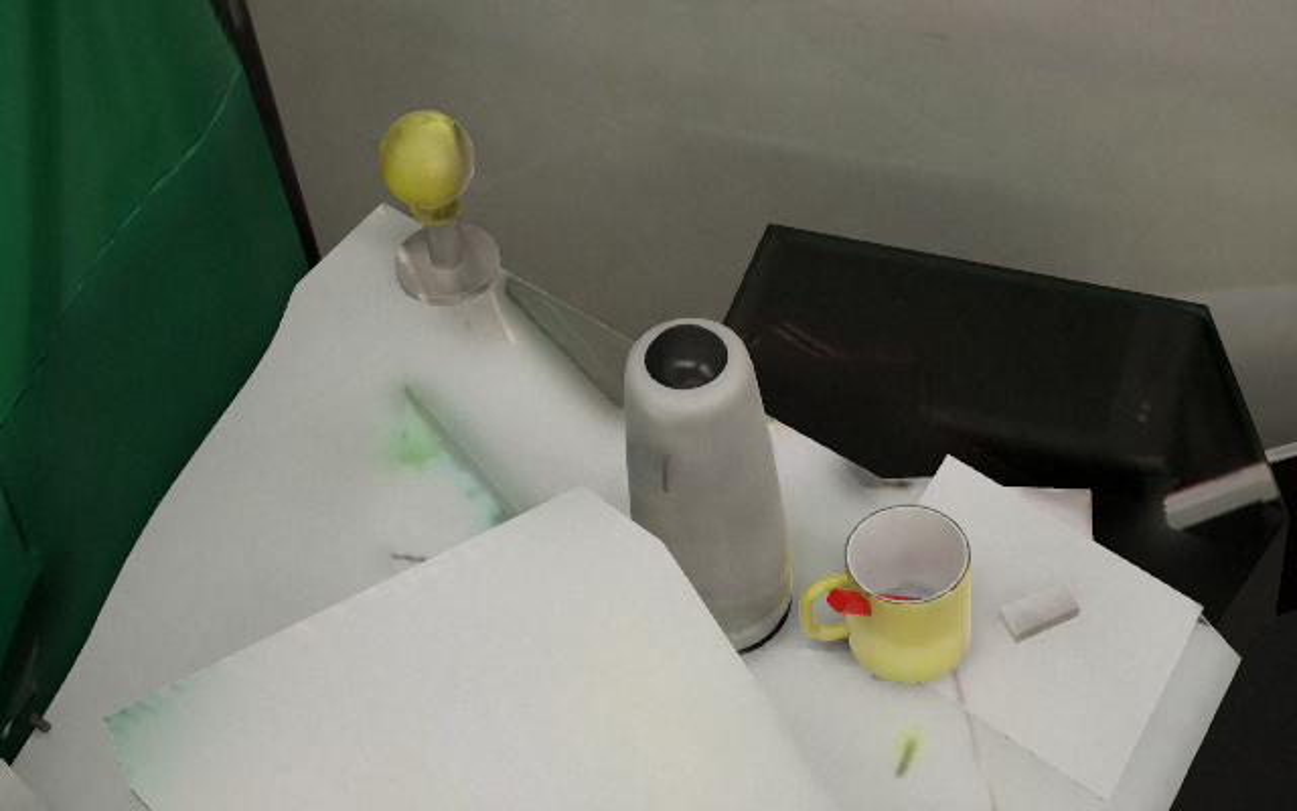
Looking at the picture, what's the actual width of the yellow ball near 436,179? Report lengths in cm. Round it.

To grasp the yellow ball near 436,179, the gripper must open about 7cm.

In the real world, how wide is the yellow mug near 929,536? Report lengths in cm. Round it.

The width across the yellow mug near 929,536 works out to 10cm.

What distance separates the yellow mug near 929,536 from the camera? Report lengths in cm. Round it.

From where the picture was taken, the yellow mug near 929,536 is about 192cm away.

